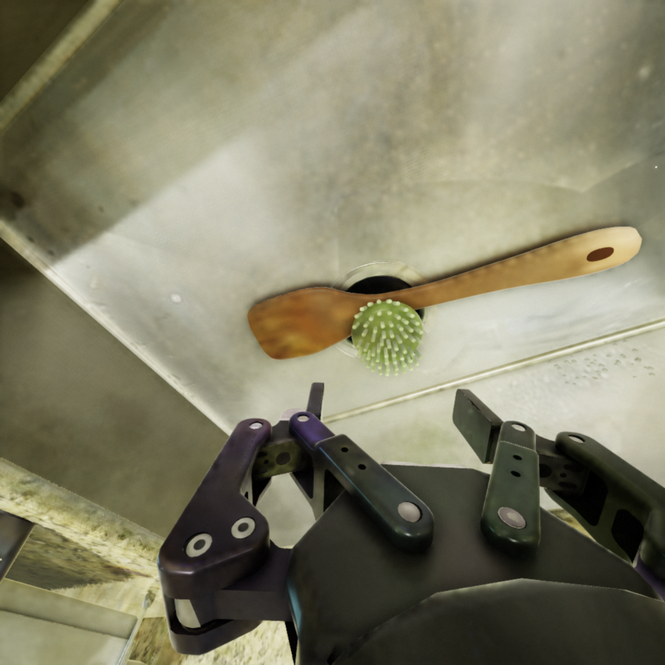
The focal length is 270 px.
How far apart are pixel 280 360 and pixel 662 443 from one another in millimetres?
316

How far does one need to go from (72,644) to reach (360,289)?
43.5cm

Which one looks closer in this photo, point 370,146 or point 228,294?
point 370,146

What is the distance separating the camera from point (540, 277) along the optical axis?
23.0 centimetres

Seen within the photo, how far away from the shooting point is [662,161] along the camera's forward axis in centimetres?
18.6

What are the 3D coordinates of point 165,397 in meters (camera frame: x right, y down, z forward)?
(-0.196, 0.076, 0.317)

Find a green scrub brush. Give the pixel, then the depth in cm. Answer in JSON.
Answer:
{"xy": [388, 337], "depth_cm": 25.7}

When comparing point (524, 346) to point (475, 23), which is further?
point (524, 346)

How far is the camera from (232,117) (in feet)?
0.608

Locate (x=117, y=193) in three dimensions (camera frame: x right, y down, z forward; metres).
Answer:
(-0.172, -0.111, 0.217)

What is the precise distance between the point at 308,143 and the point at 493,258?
0.176m

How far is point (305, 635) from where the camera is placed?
5.0cm

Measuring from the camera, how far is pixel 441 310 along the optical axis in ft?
0.873

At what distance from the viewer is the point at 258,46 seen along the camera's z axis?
0.165 meters

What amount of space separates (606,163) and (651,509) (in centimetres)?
22.6

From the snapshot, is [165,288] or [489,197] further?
[165,288]

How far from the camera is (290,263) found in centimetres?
24.6

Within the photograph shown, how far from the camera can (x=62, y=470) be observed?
0.711 feet
